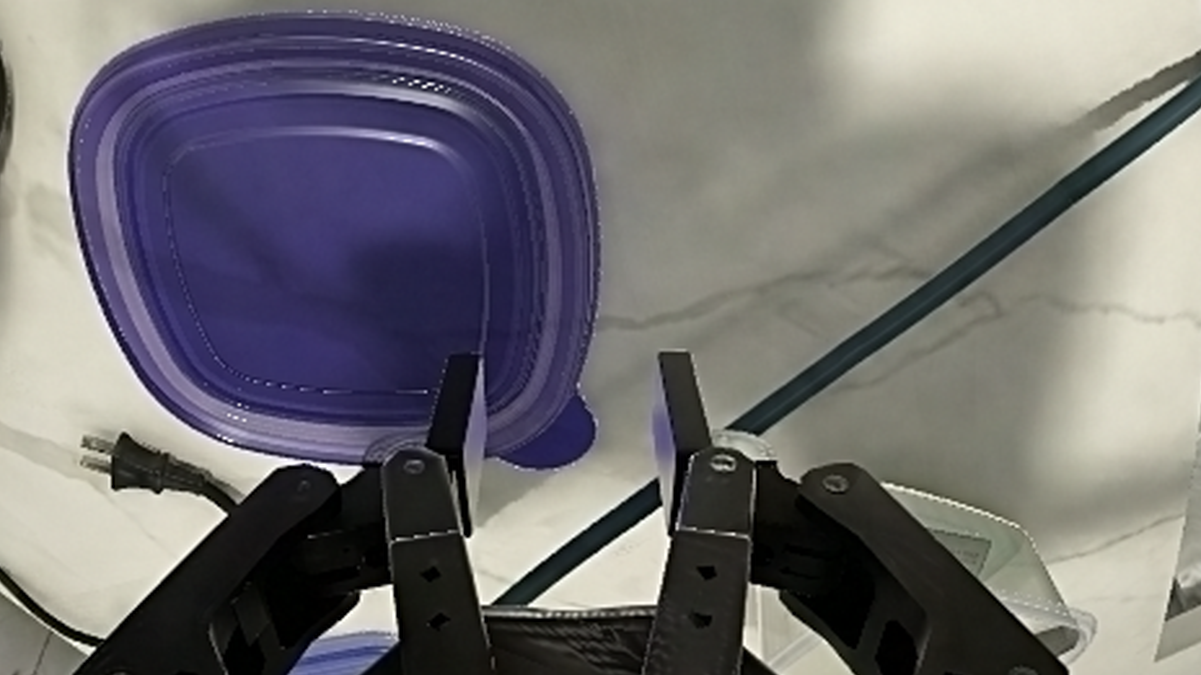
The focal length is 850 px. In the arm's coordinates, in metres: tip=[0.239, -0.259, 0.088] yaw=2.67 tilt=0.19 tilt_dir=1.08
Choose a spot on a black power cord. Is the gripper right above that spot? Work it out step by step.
Black power cord: pixel (125, 459)
Where the gripper would land: (569, 213)
Error right in the picture: about -0.179 m
Error up in the picture: about -0.109 m
Picture right, in the arm's axes = (cos(yaw), sin(yaw)) = (cos(2.67), sin(2.67)) = (-0.891, 0.454)
Picture up, in the arm's axes = (-sin(yaw), cos(yaw)) = (-0.454, -0.891)
Move = error right * picture right + error up * picture up = -0.179 * (-0.891, 0.454) + (-0.109) * (-0.454, -0.891) = (0.209, 0.016) m
Goal = tip + move = (0.239, -0.259) + (0.209, 0.016) = (0.448, -0.243) m
Length of the move = sqrt(0.209^2 + 0.016^2) = 0.210 m
Lined up (within 0.02 m)? 0.210 >= 0.02, so no
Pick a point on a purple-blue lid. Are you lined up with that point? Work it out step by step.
Purple-blue lid: pixel (371, 177)
Where the gripper would land: (569, 213)
Error right in the picture: about -0.057 m
Error up in the picture: about 0.009 m
Picture right, in the arm's axes = (cos(yaw), sin(yaw)) = (cos(2.67), sin(2.67)) = (-0.891, 0.454)
Picture up, in the arm's axes = (-sin(yaw), cos(yaw)) = (-0.454, -0.891)
Move = error right * picture right + error up * picture up = -0.057 * (-0.891, 0.454) + 0.009 * (-0.454, -0.891) = (0.047, -0.034) m
Goal = tip + move = (0.239, -0.259) + (0.047, -0.034) = (0.286, -0.293) m
Length of the move = sqrt(0.047^2 + (-0.034)^2) = 0.058 m
Lined up (within 0.02 m)? 0.058 >= 0.02, so no
